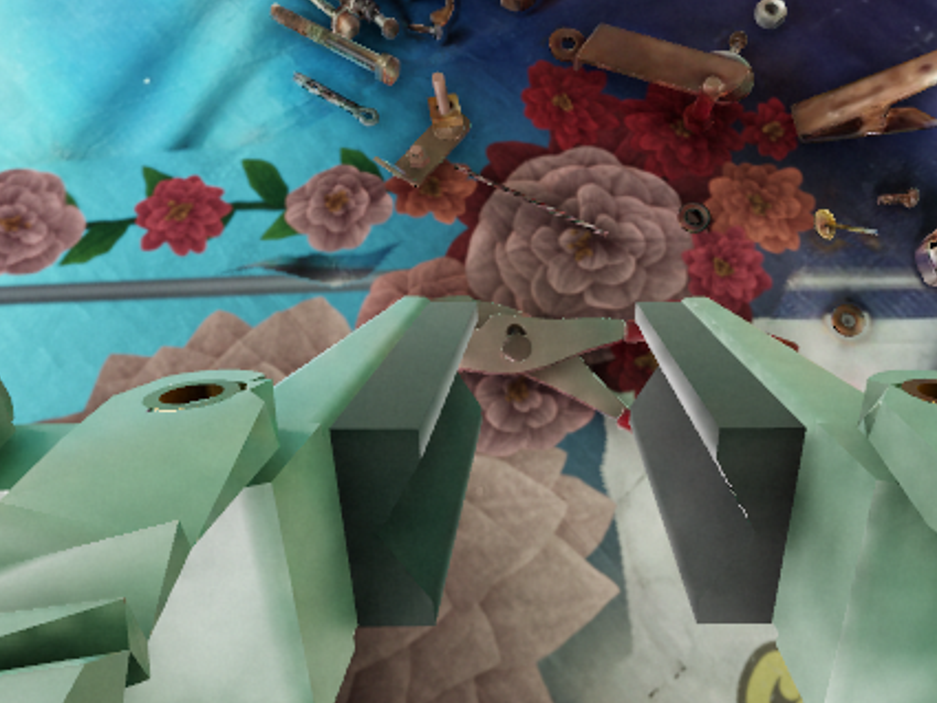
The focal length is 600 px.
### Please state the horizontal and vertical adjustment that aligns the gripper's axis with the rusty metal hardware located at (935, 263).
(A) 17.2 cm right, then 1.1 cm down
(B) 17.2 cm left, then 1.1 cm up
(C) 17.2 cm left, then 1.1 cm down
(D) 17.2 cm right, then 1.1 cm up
(A) 17.2 cm right, then 1.1 cm down

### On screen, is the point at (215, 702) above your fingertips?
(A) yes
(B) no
(B) no

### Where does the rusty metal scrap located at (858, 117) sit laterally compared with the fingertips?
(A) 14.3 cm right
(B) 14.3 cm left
(A) 14.3 cm right

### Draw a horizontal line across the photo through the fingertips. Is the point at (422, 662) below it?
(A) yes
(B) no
(A) yes

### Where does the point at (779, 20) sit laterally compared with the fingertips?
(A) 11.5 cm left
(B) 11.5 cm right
(B) 11.5 cm right

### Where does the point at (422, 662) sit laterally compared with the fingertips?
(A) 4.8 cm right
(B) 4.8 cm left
(B) 4.8 cm left

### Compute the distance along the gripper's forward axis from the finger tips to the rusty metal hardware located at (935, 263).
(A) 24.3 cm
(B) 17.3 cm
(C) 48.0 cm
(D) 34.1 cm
(B) 17.3 cm

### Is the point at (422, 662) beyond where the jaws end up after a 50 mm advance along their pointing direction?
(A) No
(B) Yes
(B) Yes

